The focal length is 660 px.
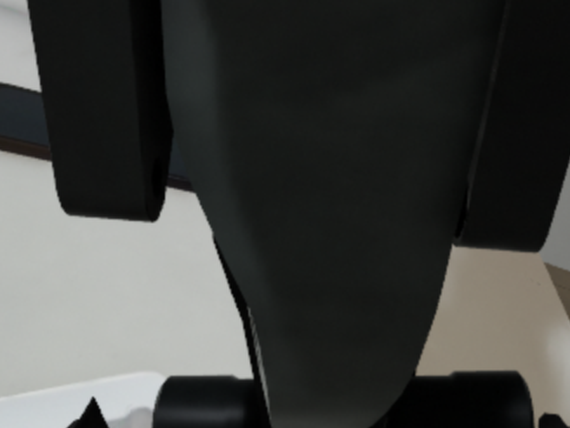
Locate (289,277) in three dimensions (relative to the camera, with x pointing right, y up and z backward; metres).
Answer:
(0.000, -0.006, -0.061)

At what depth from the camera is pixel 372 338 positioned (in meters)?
0.066

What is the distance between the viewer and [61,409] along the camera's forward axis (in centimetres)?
26.5

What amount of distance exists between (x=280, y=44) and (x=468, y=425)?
3.11 inches

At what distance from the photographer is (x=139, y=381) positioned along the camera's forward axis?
0.287 meters

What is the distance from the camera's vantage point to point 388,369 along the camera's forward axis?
0.229ft

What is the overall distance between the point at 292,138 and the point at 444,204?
1.4 cm

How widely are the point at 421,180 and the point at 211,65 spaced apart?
0.019 metres

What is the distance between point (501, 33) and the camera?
46mm

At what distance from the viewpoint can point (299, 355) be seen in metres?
0.069

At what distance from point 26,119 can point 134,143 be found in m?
0.468

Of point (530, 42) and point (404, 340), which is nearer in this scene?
point (530, 42)

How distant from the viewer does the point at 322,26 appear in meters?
0.048

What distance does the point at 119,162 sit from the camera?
5.2 centimetres

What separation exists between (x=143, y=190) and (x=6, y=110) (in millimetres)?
472

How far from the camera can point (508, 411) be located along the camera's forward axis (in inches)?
4.12

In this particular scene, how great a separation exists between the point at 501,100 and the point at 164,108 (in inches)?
1.08

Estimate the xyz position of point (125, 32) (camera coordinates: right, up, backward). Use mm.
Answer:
(-11, 12, -48)

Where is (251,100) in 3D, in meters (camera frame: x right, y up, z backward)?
(-0.002, 0.008, -0.051)
